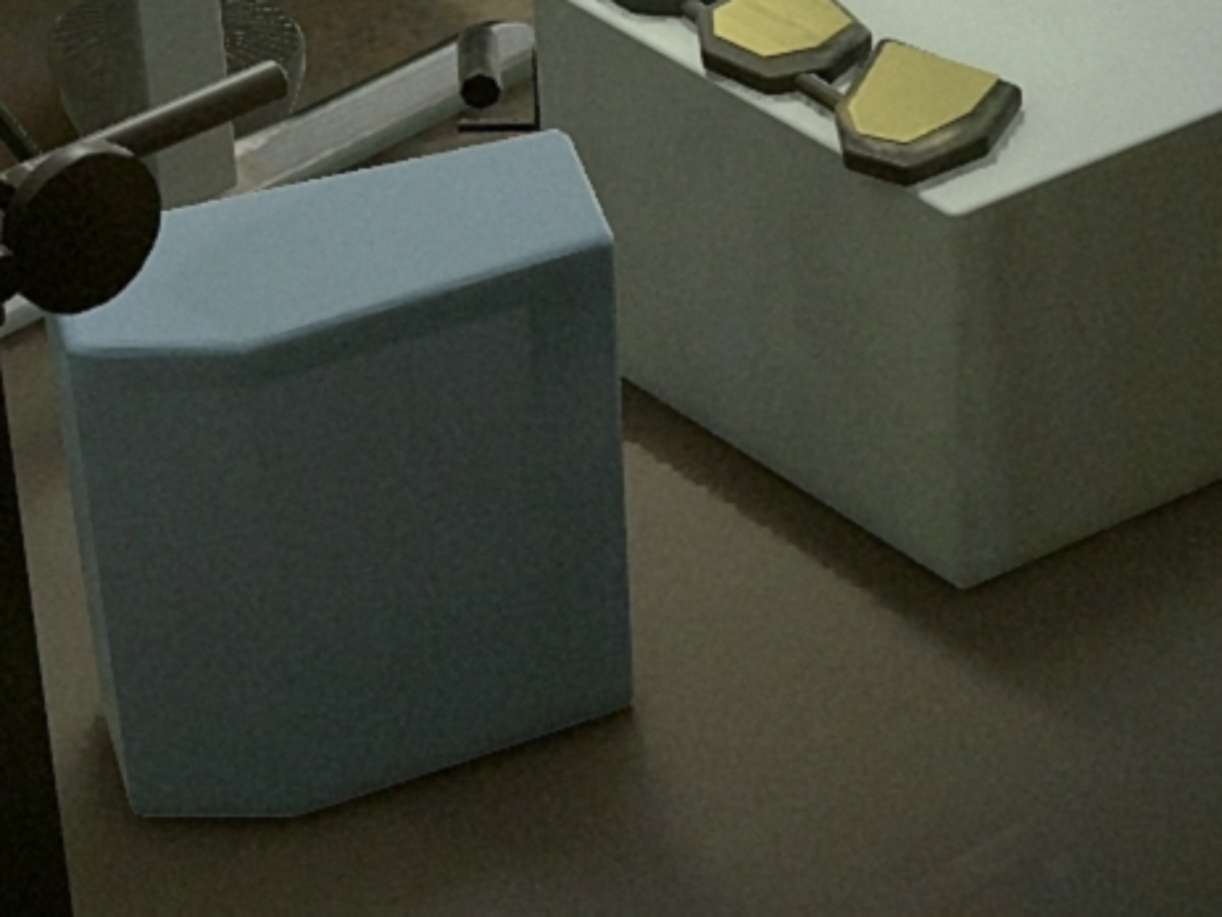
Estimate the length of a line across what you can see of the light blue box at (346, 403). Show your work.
Real size: about 42.0 cm
Opposite edges: (314, 179), (402, 782)
Size in pixels = sqrt((402 - 314)^2 + (782 - 179)^2) = 609 px
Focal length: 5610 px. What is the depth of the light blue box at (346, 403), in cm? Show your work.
Depth = focal length * real size / size in pixels = 5610 * 42.0 / 609 = 386.9 cm
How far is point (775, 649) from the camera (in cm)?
391.9
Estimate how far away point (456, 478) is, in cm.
370.5
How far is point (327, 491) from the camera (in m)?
3.666
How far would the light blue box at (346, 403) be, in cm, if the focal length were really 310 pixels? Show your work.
Depth = focal length * real size / size in pixels = 310 * 42.0 / 609 = 21.4 cm
